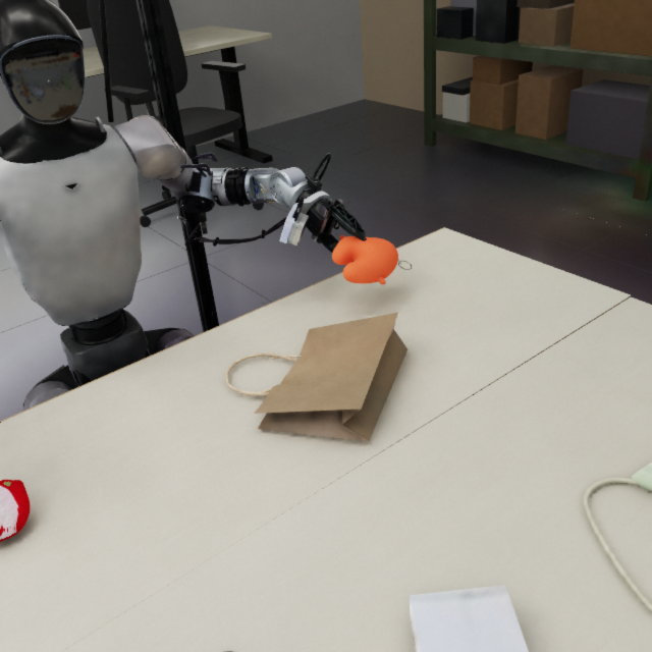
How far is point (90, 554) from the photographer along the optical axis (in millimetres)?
737

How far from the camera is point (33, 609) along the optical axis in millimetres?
683

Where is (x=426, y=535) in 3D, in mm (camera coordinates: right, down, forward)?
(104, 218, 723)

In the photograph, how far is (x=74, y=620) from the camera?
668 mm

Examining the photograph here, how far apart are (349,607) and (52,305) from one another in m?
0.69

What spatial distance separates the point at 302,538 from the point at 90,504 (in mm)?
256

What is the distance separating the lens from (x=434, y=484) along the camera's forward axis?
2.573 feet

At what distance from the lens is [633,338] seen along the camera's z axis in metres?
1.00

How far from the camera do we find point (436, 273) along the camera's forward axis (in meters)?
1.22

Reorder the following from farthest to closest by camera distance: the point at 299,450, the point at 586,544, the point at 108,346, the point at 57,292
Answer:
the point at 108,346 > the point at 57,292 > the point at 299,450 > the point at 586,544

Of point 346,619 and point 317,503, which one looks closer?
point 346,619

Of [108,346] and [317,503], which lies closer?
[317,503]

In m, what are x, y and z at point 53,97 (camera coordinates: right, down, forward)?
(-0.358, -0.301, 0.912)

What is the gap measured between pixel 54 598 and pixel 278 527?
23.3 centimetres

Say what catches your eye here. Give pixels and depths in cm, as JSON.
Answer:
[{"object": "brown paper bag", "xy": [348, 375], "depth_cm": 89.4}, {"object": "orange plush toy", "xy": [372, 269], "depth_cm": 108.5}, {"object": "light green bag", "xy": [645, 472], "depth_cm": 74.9}]

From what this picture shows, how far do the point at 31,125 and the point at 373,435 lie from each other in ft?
2.06

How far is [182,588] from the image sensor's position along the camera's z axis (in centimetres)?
69.0

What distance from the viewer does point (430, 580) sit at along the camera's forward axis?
2.215 feet
